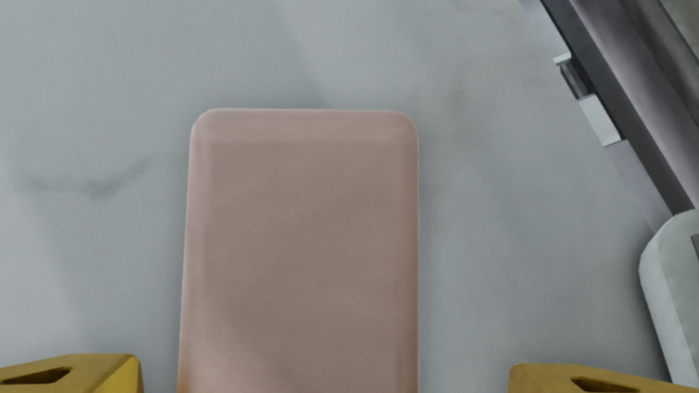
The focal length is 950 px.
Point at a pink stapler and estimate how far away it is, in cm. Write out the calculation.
Pixel: (326, 208)
Edge pixels: (179, 332), (418, 332)
Span in pixels = 418 - 179 = 239 px
True span ~ 2.4 cm
Depth = focal length * true span / span in pixels = 950 * 2.4 / 239 = 9.5 cm
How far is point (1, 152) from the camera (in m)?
0.147
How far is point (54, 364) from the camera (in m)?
0.091
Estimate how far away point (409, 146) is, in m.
0.101
